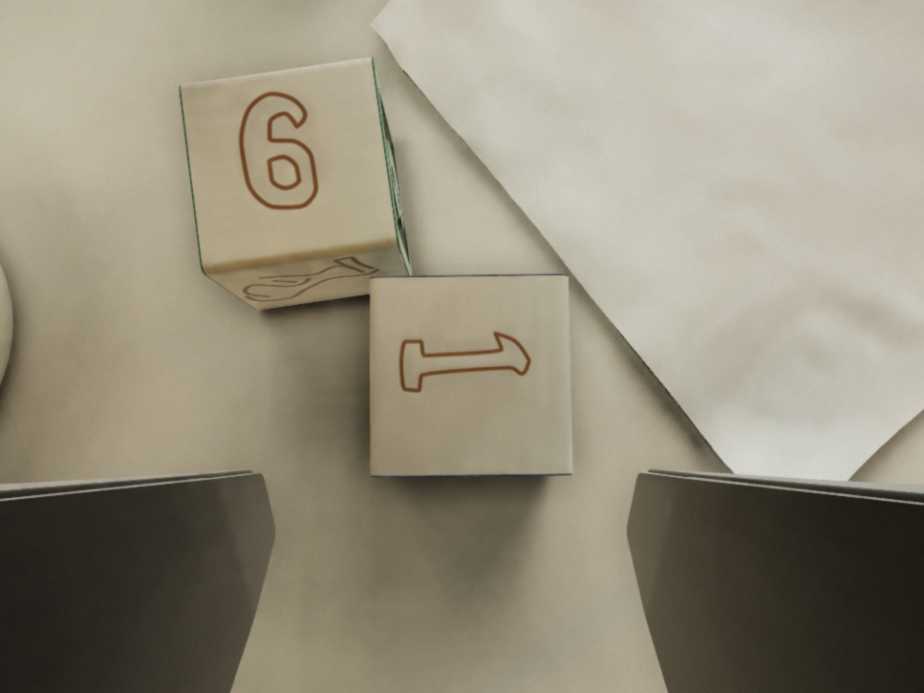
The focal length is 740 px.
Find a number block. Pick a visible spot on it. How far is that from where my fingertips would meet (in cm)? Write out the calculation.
Where the fingertips would meet: pixel (451, 499), depth ≈ 9.9 cm
Number block: pixel (475, 374), depth ≈ 11.0 cm
Forward = object depth - fingertip depth = 11.0 - 9.9 = 1.1 cm
Right of the fingertips ≈ 0.3 cm
Down from the fingertips ≈ -1.7 cm
Total distance = sqrt(forward^2 + right^2 + down^2) = sqrt(1.1^2 + 0.3^2 + (-1.7)^2) = 2.0 cm
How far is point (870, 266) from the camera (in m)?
0.139
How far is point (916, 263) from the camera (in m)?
0.140
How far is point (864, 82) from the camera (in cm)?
14.2
